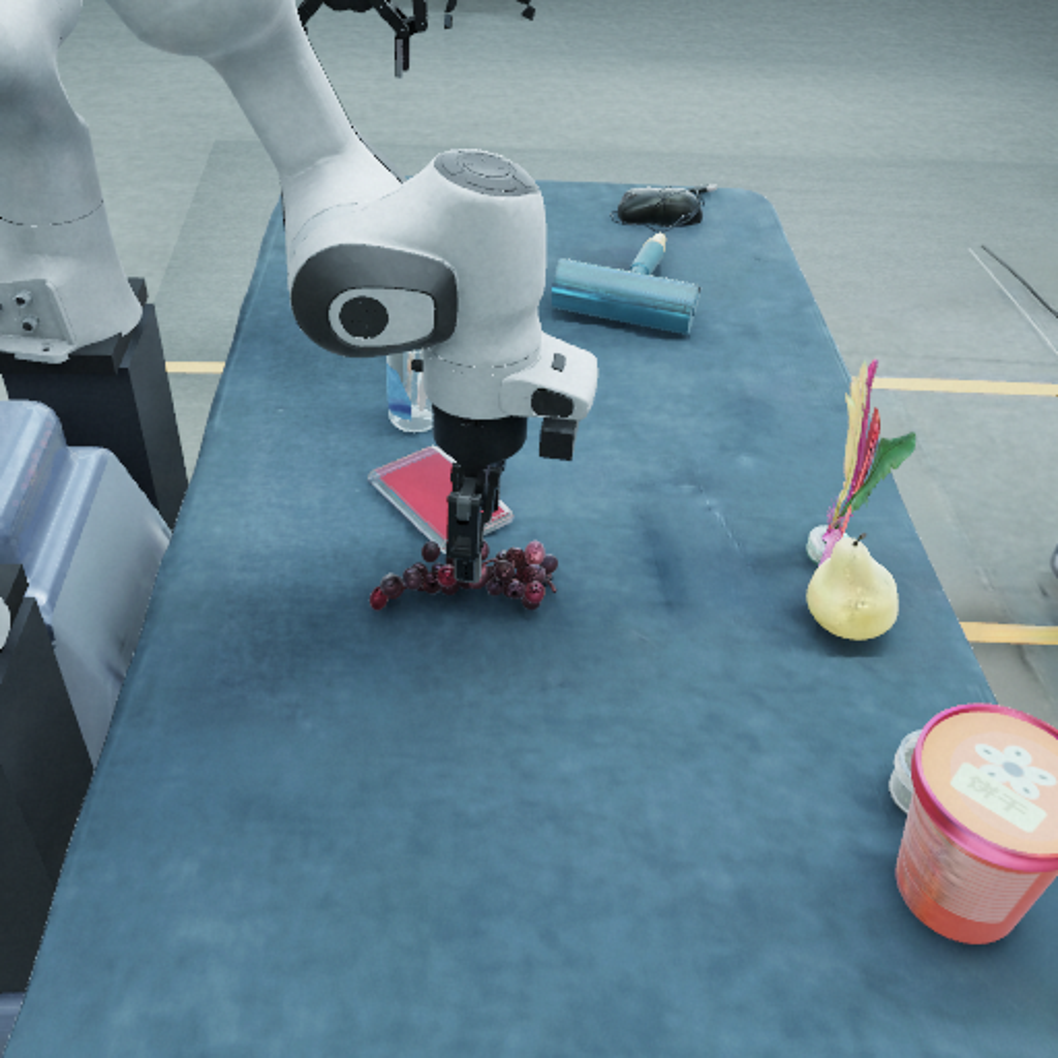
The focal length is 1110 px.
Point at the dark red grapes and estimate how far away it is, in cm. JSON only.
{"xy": [534, 561], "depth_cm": 97.9}
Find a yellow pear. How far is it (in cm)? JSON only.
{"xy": [866, 594], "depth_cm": 93.7}
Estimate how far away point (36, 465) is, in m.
1.08
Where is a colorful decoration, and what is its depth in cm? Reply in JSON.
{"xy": [858, 461], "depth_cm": 99.4}
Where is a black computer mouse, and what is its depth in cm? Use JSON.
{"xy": [631, 209], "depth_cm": 154.8}
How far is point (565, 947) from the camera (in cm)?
74.8
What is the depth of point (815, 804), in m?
0.84
